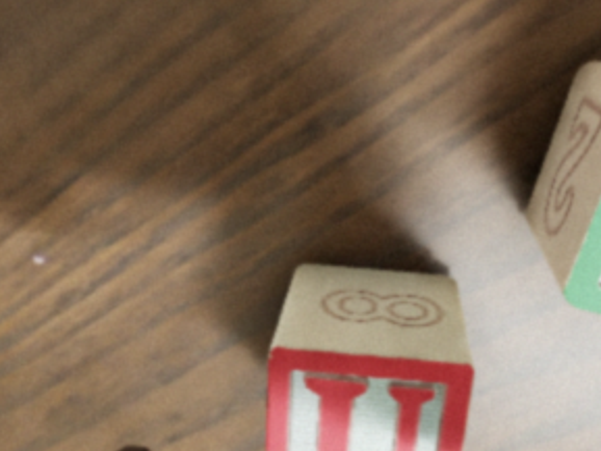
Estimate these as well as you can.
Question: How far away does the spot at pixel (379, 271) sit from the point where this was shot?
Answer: That's 5.0 in.

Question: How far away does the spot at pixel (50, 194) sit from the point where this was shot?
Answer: That's 5.2 in.

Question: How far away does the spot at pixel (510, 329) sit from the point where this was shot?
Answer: That's 5.1 in.

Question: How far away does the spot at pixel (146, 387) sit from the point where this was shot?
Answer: That's 5.7 in.

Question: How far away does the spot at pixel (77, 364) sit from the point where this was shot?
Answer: That's 5.7 in.

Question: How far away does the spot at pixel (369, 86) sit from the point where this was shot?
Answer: That's 4.6 in.

